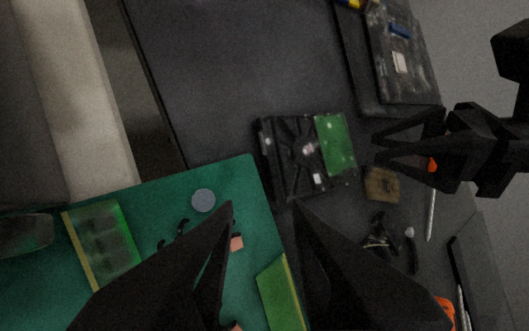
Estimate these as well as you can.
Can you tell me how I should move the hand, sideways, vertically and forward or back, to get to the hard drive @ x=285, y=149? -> To get to the hard drive @ x=285, y=149: 2.5 cm right, 0.2 cm up and 9.0 cm forward.
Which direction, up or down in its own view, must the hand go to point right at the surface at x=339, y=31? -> I'd say up.
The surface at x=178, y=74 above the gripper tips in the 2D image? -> Yes.
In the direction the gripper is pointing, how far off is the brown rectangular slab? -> That'd be 16.3 cm.
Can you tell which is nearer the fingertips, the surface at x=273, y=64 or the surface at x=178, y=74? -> Closer one's the surface at x=178, y=74.
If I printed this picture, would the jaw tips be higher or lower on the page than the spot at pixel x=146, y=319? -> The jaw tips are higher in the picture.
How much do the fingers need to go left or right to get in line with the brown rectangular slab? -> 21.6 cm right to line up with the brown rectangular slab.
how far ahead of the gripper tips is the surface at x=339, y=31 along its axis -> 28.8 cm more.
